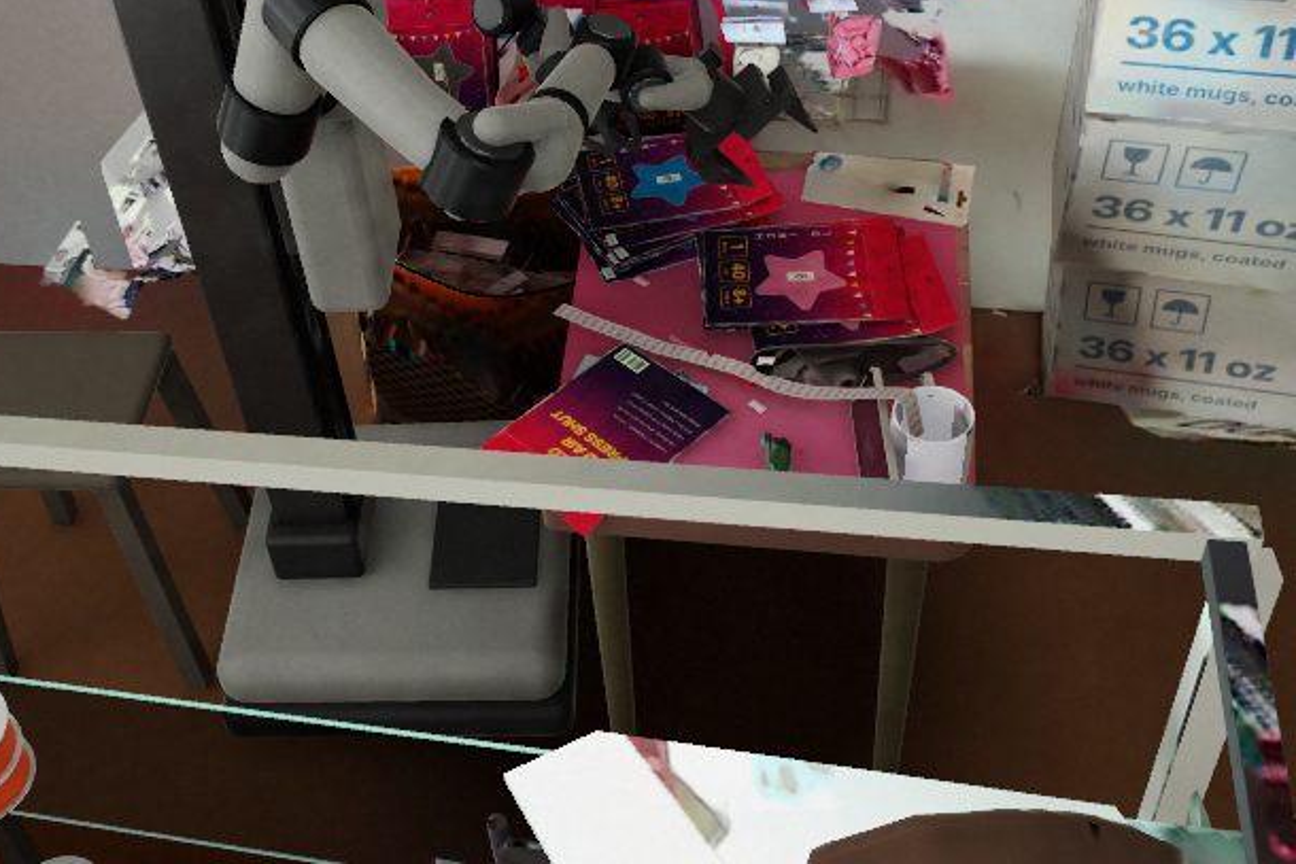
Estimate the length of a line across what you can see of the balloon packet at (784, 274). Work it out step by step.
Real span ≈ 23.5 cm
Endpoints: (703, 277), (902, 270)
Apparent span = √((902 − 703)² + (277 − 270)²) = 199 px
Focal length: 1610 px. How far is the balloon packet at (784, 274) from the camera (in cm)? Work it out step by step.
Distance = focal length × real span ÷ apparent span = 1610 × 23.5 ÷ 199 = 190.1 cm
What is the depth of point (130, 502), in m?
2.162
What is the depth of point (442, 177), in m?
1.394
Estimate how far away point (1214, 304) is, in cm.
237.0
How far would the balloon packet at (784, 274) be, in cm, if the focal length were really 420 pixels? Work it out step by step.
Distance = focal length × real span ÷ apparent span = 420 × 23.5 ÷ 199 = 49.6 cm
